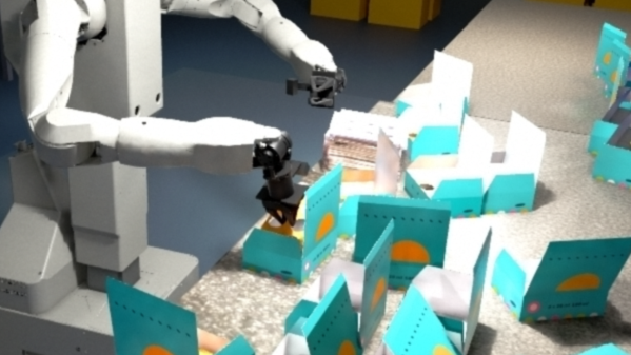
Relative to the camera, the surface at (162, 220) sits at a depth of 3.41m.
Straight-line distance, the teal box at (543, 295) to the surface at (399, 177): 0.73m.
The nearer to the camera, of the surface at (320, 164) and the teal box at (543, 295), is the teal box at (543, 295).
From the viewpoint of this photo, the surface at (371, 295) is 1.53m away.
